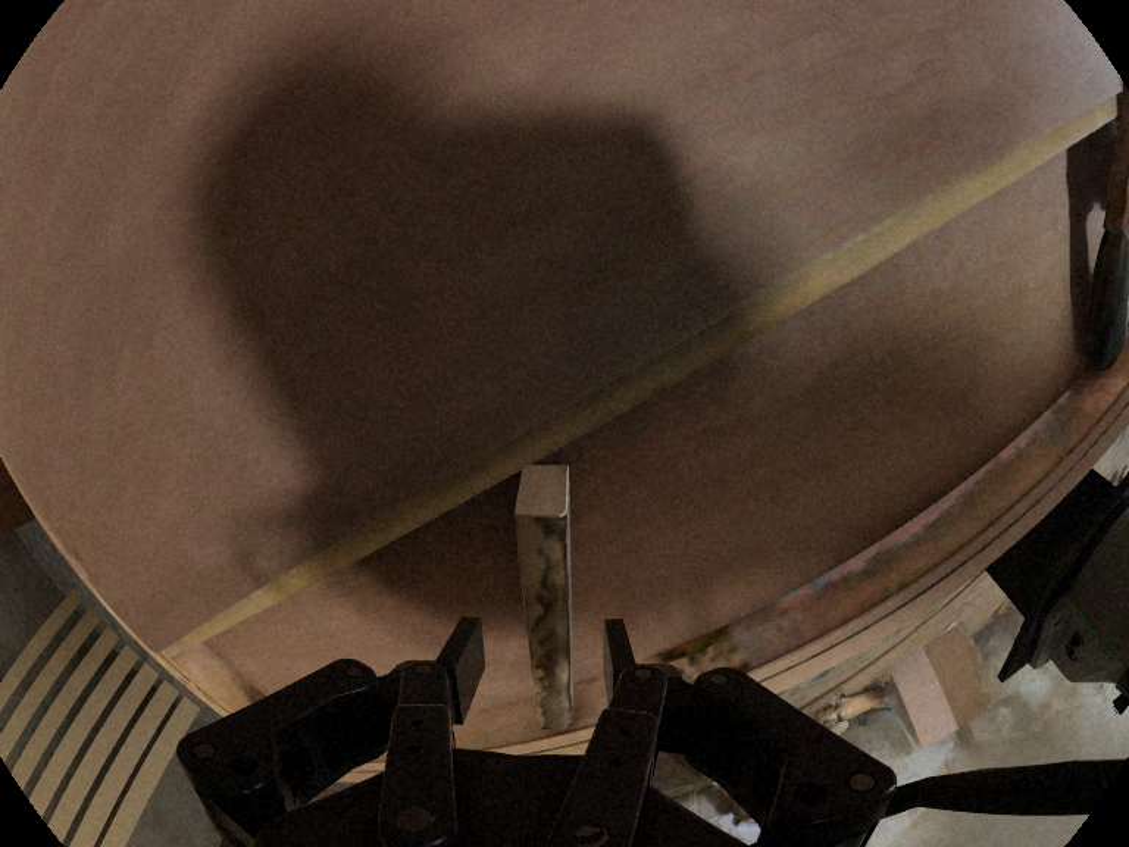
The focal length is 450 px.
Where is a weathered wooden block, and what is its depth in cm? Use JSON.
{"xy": [554, 572], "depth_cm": 16.5}
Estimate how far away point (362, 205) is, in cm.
10.6
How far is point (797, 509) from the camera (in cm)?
19.5
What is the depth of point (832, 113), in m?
0.09
